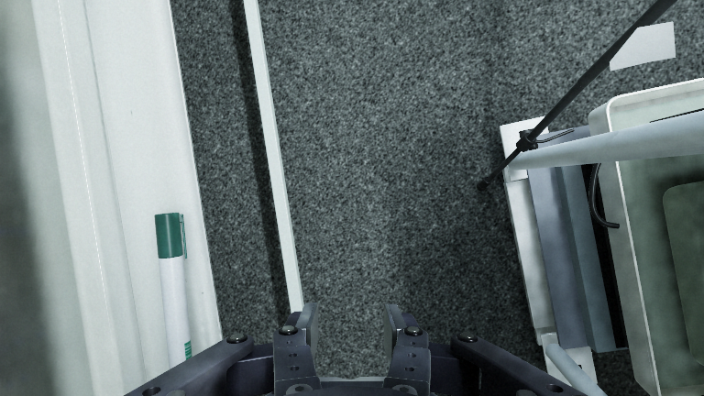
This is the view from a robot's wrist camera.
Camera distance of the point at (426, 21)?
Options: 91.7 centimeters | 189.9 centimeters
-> 91.7 centimeters
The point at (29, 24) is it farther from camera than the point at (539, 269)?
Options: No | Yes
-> No
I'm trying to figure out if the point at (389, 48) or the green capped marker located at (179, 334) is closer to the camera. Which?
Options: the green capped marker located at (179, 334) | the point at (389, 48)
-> the green capped marker located at (179, 334)
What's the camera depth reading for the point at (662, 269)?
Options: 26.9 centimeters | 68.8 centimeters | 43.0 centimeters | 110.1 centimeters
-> 68.8 centimeters
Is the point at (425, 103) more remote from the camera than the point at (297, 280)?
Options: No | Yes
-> Yes
